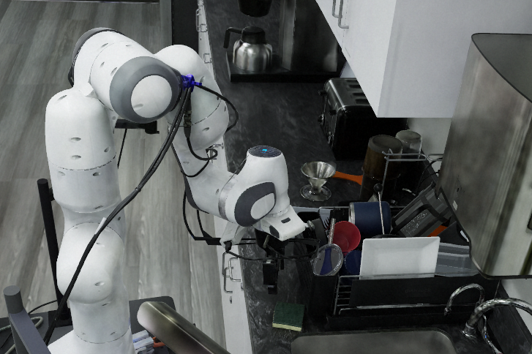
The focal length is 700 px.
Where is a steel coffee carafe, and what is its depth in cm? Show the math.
Position in the image: (248, 52)
Edge pixels: (247, 27), (247, 70)
Apparent size = 70 - 27 = 43 px
Actual size: about 16.7 cm
Distance = focal length * actual size / apparent size = 700 * 16.7 / 43 = 271.9 cm
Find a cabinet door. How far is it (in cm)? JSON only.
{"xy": [366, 28], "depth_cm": 166.2}
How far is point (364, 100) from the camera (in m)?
2.30
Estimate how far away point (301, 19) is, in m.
2.71
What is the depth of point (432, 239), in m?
1.60
